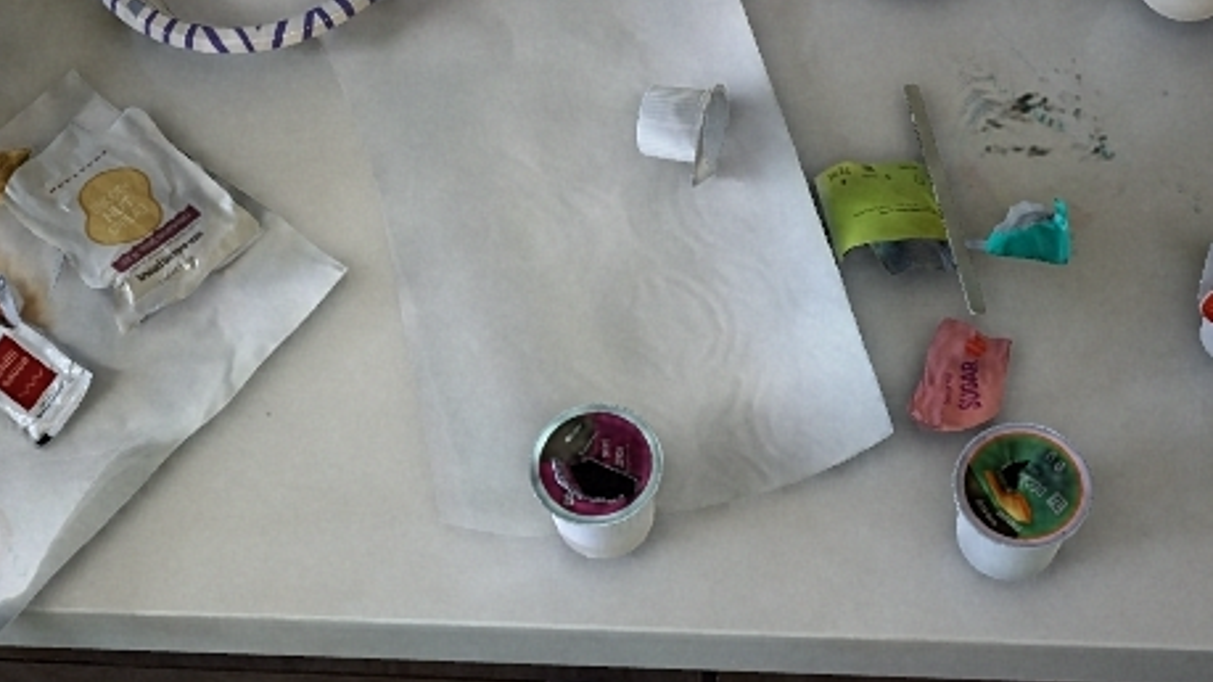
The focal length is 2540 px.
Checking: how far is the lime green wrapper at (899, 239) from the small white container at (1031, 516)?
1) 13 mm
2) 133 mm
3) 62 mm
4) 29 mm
2

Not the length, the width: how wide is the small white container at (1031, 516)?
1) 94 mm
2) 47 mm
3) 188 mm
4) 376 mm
2

